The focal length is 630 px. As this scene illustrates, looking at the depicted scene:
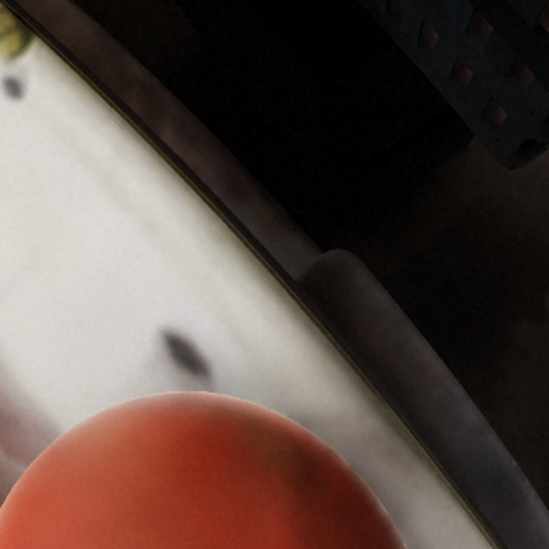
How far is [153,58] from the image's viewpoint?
1.008 m

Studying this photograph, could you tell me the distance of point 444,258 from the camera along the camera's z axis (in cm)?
93.3

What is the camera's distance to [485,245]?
0.925 m

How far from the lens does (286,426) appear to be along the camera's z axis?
100 millimetres

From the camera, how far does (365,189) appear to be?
0.748 metres

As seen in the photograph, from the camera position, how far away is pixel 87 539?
0.248 feet

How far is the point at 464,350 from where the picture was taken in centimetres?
92.2

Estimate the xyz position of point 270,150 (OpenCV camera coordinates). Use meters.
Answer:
(-0.003, -0.192, 0.975)

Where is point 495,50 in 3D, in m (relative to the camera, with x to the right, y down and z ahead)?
(0.099, -0.102, 0.263)

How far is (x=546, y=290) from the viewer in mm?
910

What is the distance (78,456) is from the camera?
89 millimetres
